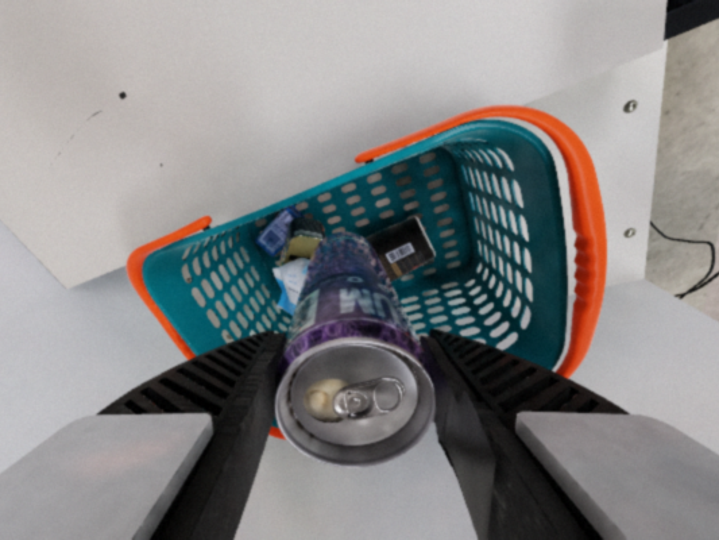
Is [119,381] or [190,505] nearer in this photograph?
[190,505]

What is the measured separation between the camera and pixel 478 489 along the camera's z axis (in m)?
0.06

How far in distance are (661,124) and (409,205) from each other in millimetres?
1042

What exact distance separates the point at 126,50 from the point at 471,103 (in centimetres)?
26.9

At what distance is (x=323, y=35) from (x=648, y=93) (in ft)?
1.21

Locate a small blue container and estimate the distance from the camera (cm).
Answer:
[275, 234], 40.1 cm

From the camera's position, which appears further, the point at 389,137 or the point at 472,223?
the point at 472,223

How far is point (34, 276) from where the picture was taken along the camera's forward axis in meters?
0.29

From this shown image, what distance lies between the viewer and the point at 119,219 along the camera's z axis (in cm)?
26.8

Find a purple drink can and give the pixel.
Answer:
(346, 362)

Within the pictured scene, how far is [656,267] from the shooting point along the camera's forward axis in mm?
1128

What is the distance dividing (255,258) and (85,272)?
8.01 inches

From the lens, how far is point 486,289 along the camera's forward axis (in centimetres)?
37.5

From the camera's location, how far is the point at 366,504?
29.7 cm

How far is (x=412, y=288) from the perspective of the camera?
44.6cm

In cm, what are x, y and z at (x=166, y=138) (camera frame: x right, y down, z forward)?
(-17.1, -11.6, 23.0)

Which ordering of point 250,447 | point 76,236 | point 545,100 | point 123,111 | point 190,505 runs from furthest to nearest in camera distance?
point 545,100, point 76,236, point 123,111, point 250,447, point 190,505

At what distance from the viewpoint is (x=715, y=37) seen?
2.654 feet

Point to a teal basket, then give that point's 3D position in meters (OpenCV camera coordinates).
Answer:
(155, 272), at (-0.198, 0.001, 0.252)

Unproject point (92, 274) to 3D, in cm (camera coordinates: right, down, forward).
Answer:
(-31.7, 0.5, 30.2)
